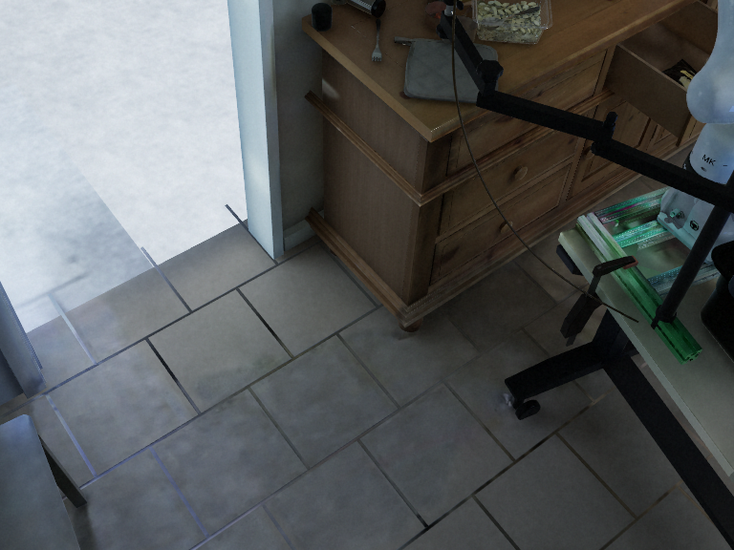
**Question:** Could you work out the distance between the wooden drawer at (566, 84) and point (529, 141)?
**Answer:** 0.17 m

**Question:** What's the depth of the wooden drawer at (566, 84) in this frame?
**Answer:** 2.19 m

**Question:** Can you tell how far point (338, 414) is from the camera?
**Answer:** 2.40 m

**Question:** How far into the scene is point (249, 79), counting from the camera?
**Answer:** 2.20 m

